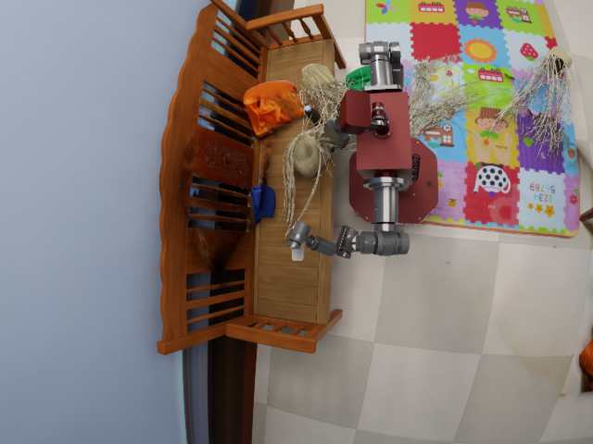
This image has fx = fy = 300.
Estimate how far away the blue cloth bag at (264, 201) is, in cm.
187.5
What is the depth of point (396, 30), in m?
2.02
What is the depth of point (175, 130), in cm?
128.6
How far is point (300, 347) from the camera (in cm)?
142.7
